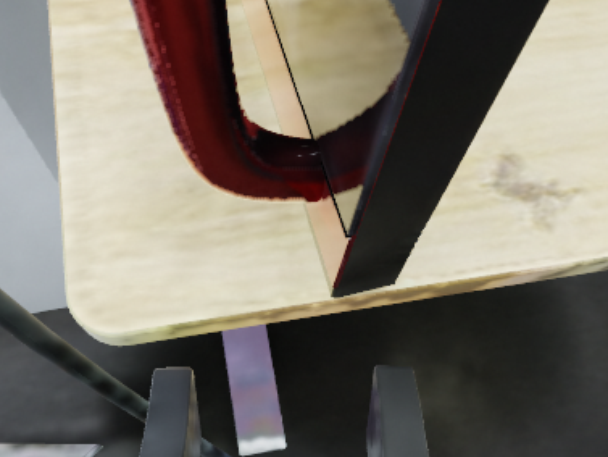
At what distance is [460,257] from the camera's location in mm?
271

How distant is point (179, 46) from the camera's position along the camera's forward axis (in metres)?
0.122

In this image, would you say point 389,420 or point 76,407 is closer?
point 389,420

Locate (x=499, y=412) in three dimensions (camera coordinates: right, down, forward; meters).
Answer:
(0.325, 0.307, 1.061)

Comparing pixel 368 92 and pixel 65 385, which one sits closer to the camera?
pixel 368 92

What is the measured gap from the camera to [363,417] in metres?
1.045

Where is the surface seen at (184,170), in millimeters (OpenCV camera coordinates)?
(-52, -25, 279)

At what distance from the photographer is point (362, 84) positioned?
0.138 m

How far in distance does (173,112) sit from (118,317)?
0.134 metres

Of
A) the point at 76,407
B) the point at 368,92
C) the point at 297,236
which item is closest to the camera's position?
the point at 368,92

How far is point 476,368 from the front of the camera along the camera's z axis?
3.574ft

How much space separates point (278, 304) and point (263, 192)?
83 mm

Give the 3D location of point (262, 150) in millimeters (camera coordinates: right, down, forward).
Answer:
(-11, -20, 170)

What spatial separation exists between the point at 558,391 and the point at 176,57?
110.3cm

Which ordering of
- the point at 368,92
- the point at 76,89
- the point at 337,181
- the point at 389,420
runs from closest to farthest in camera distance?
1. the point at 389,420
2. the point at 368,92
3. the point at 337,181
4. the point at 76,89

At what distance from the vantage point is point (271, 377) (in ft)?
3.362

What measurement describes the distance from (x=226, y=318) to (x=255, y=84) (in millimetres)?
112

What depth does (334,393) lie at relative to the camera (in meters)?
1.059

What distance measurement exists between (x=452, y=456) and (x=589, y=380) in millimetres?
275

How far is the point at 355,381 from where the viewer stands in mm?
1069

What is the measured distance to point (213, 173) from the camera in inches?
6.55

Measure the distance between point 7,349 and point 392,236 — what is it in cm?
104.2
